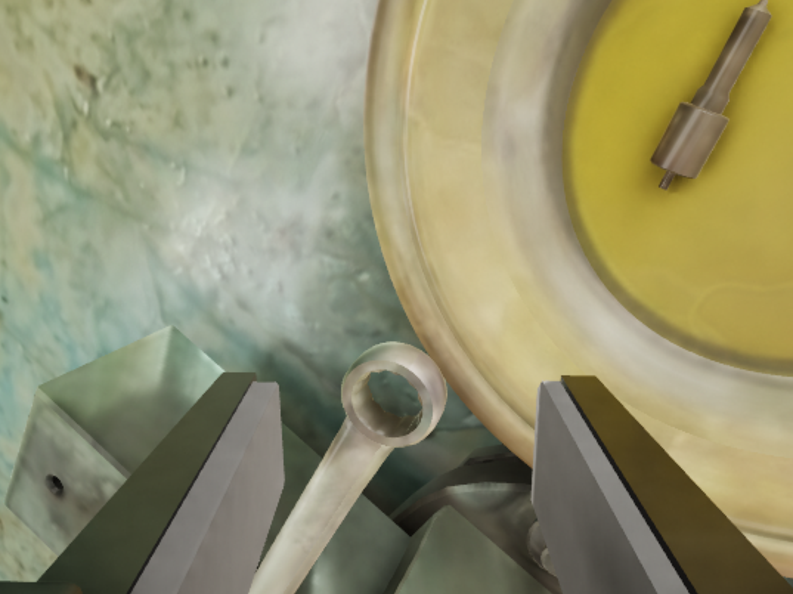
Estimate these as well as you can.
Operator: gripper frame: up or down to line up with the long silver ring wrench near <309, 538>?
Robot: Down
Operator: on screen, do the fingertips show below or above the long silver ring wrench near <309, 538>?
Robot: Above
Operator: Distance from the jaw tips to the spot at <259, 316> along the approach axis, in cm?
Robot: 19.5 centimeters
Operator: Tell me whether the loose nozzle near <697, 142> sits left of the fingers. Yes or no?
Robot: No
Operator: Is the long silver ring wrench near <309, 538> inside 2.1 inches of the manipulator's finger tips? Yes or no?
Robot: No
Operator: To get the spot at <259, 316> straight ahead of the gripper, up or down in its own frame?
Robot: Down
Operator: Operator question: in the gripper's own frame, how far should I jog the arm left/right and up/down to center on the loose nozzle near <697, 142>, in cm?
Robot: 7.9 centimeters right, then 3.1 centimeters up
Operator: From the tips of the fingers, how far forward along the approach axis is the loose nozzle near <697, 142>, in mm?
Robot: 116 millimeters
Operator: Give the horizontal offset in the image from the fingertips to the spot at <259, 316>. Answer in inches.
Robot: 2.5 inches left
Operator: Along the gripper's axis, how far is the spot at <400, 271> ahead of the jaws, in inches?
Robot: 5.2 inches
